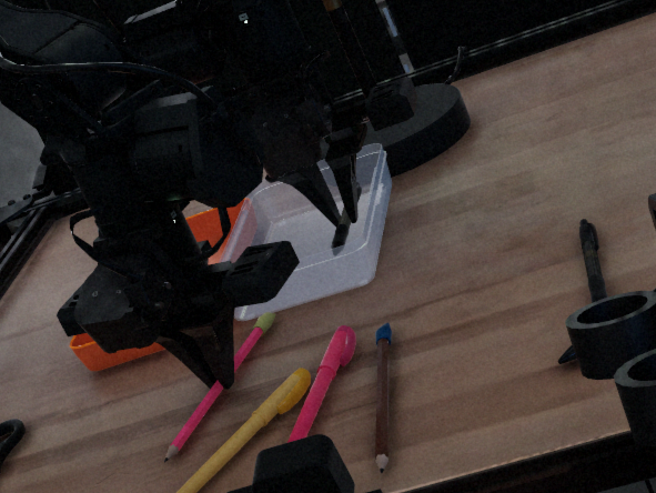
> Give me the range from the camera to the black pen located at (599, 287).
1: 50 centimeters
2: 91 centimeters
2
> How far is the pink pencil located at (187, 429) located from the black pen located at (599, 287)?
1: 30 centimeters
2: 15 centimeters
1
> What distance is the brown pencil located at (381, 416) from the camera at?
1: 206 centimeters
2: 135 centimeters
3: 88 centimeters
3
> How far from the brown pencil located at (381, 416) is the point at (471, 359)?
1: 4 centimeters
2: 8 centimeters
2
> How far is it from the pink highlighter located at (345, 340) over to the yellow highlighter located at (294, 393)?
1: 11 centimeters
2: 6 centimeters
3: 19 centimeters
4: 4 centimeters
2
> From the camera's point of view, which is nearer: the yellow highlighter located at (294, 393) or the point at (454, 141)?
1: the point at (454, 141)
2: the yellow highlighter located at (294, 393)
2
